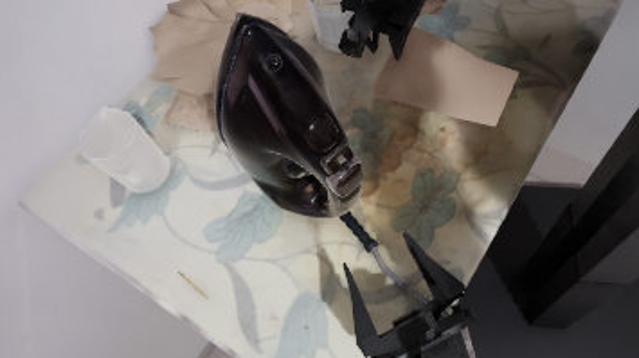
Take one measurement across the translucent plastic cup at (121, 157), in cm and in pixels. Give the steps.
Physical span ≈ 7.2 cm
Endpoints: (109, 174), (143, 129)
Apparent span = √((143 - 109)² + (174 - 129)²) = 56 px
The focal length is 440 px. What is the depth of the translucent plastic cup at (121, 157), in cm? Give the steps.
Distance from the camera = focal length × physical span / apparent span = 440 × 7.2 / 56 = 56.6 cm
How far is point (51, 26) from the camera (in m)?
0.58
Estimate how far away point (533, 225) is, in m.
1.13
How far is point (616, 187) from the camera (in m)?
0.62
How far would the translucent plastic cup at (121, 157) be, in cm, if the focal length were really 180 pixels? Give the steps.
Distance from the camera = focal length × physical span / apparent span = 180 × 7.2 / 56 = 23.1 cm
